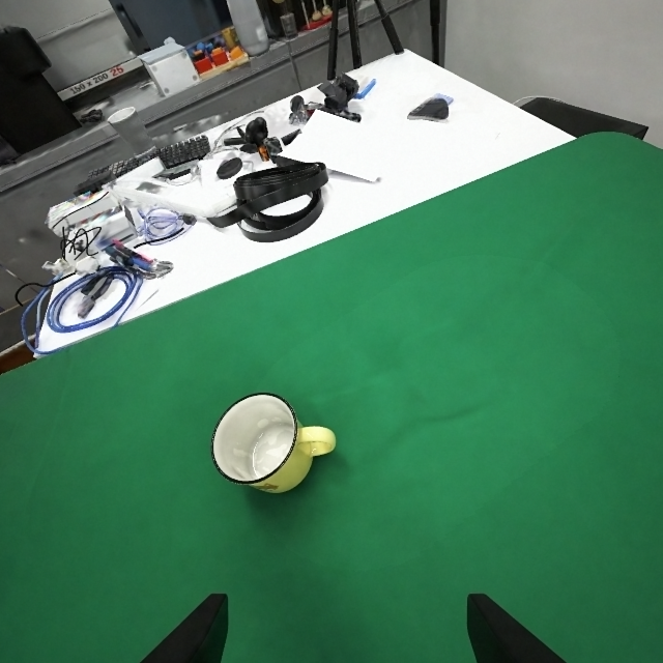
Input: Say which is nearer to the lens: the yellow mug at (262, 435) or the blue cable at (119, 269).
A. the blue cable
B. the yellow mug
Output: B. the yellow mug
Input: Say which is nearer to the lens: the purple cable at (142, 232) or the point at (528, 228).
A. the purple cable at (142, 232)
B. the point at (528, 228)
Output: B. the point at (528, 228)
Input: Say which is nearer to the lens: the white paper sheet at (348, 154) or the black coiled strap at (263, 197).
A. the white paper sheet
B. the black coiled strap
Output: B. the black coiled strap
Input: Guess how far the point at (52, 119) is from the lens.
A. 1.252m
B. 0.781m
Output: A. 1.252m
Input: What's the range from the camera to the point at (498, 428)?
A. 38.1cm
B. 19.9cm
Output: A. 38.1cm
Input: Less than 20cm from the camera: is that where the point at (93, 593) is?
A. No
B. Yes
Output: A. No
